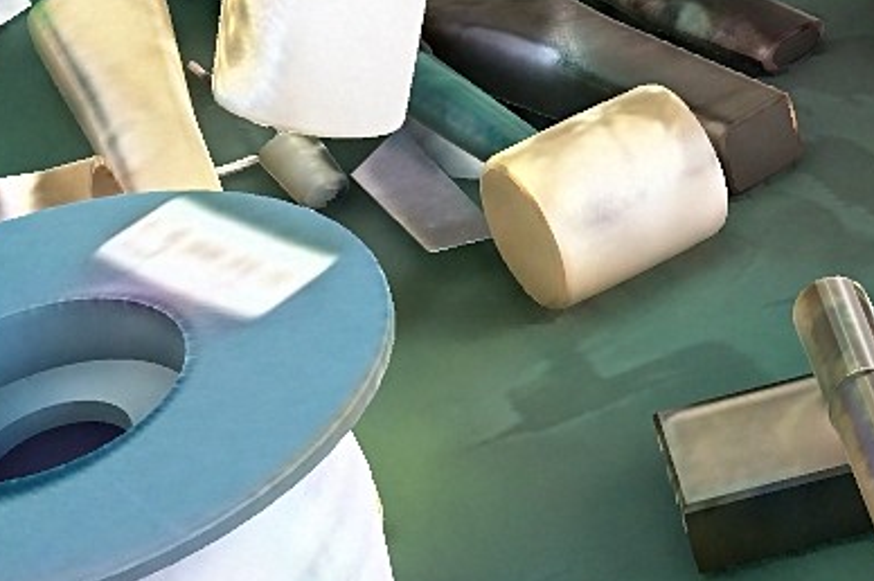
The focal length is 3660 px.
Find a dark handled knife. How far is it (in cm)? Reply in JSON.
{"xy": [728, 21], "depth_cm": 113.1}
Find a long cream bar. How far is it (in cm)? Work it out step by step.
Position in the image: (93, 25)
Opposite edges: (71, 110), (184, 76)
Size in pixels = sqrt((184 - 71)^2 + (110 - 76)^2) = 118 px
Actual size: about 3.8 cm
Depth = focal length * actual size / size in pixels = 3660 * 3.8 / 118 = 117.9 cm
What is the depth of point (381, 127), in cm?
97.5
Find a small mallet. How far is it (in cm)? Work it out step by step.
Position in the image: (600, 163)
Opposite edges: (479, 194), (640, 85)
Size in pixels = sqrt((640 - 479)^2 + (194 - 85)^2) = 194 px
Actual size: about 5.5 cm
Depth = focal length * actual size / size in pixels = 3660 * 5.5 / 194 = 103.8 cm
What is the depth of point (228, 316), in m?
0.799
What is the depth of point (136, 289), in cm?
81.9
